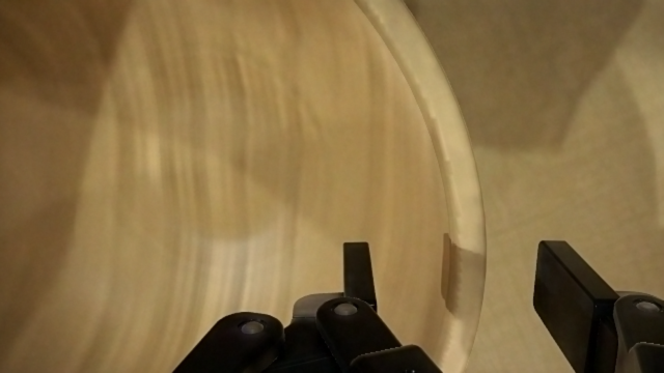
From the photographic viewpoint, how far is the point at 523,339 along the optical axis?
1.043 feet

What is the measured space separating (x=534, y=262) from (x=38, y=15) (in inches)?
10.73

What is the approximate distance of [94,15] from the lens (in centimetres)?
27.9

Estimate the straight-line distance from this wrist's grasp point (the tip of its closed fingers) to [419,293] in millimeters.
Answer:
63

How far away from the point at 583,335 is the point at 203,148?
0.230m

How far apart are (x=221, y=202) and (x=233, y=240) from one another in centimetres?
2.3

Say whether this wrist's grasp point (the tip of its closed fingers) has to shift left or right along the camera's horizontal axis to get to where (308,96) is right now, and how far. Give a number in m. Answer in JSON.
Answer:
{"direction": "left", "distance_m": 0.045}

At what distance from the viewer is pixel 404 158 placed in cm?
24.3

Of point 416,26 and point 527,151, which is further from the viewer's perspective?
point 527,151

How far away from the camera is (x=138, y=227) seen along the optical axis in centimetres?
33.0

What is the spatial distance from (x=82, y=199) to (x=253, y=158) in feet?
0.328

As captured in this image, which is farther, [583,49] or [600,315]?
[583,49]

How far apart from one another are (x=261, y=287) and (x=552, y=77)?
184 millimetres

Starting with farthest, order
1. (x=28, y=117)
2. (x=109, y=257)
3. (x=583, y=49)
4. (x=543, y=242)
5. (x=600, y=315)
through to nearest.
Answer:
(x=109, y=257) > (x=28, y=117) > (x=583, y=49) > (x=543, y=242) > (x=600, y=315)

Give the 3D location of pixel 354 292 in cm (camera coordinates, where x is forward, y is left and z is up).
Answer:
(13.1, -0.5, -2.4)

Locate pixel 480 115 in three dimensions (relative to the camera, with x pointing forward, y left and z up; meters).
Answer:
(0.289, -0.074, 0.035)

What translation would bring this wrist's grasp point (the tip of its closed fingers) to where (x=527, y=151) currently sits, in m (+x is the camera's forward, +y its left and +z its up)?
(0.122, -0.063, 0.041)

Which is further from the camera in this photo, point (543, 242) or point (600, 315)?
point (543, 242)

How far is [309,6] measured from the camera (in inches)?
9.42

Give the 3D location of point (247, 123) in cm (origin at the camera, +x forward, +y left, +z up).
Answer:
(30.6, 4.5, 3.3)

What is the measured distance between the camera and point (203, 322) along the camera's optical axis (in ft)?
1.055

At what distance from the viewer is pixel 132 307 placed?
1.064 ft

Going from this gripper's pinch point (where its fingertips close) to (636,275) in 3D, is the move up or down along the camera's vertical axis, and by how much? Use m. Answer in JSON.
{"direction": "down", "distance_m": 0.021}

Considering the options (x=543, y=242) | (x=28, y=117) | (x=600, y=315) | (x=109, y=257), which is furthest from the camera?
(x=109, y=257)

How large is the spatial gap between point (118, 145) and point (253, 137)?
7.7 centimetres

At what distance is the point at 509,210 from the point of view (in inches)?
11.80

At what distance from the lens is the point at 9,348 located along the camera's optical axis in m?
0.290
